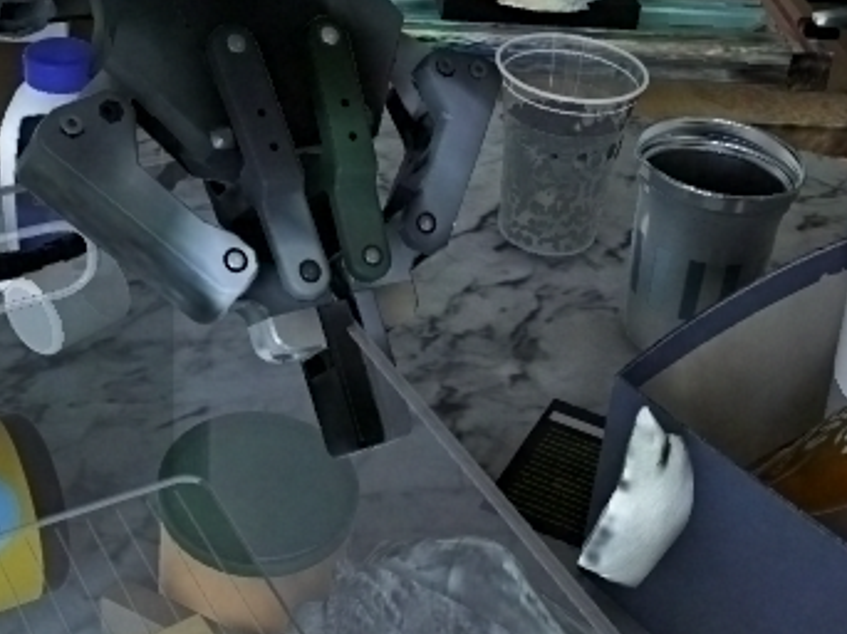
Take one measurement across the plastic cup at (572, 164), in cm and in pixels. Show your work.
Real size ≈ 14.3 cm
Endpoints: (572, 34), (572, 255)
Size in pixels = 255 − 34 = 221 px
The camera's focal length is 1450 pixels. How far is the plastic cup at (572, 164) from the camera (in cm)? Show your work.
Distance = focal length × real size ÷ size in pixels = 1450 × 14.3 ÷ 221 = 93.8 cm
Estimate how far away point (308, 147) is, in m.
0.362
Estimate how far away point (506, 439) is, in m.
0.772
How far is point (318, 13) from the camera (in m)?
0.373
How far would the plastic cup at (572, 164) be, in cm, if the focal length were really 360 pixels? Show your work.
Distance = focal length × real size ÷ size in pixels = 360 × 14.3 ÷ 221 = 23.3 cm
